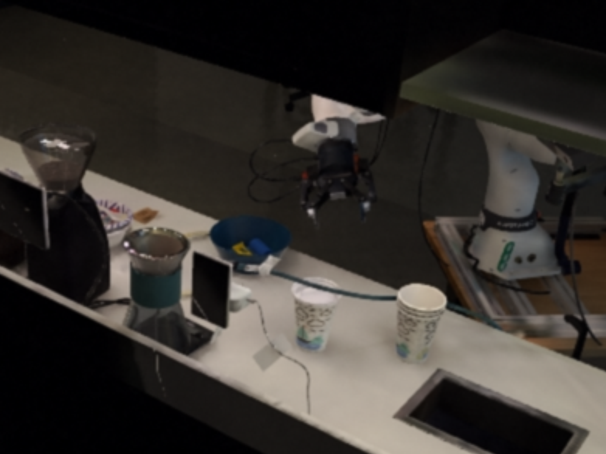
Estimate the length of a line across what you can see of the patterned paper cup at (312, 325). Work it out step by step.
True size ≈ 6.9 cm
Edge pixels: (294, 325), (331, 325)
Apparent size = 331 - 294 = 37 px
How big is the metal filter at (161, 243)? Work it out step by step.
True size ≈ 10.7 cm
Edge pixels: (124, 243), (187, 243)
Apparent size = 187 - 124 = 63 px
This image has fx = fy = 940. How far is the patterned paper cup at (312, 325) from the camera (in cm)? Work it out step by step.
Depth = focal length · true size / apparent size = 940 · 6.9 / 37 = 175.3 cm
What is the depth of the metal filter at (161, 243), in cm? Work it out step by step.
Depth = focal length · true size / apparent size = 940 · 10.7 / 63 = 159.7 cm
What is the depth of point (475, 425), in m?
1.759
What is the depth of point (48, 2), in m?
1.375
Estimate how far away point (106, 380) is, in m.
1.731
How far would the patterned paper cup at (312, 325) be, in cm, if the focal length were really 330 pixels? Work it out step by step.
Depth = focal length · true size / apparent size = 330 · 6.9 / 37 = 61.5 cm
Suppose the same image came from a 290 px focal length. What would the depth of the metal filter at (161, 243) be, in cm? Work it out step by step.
Depth = focal length · true size / apparent size = 290 · 10.7 / 63 = 49.3 cm
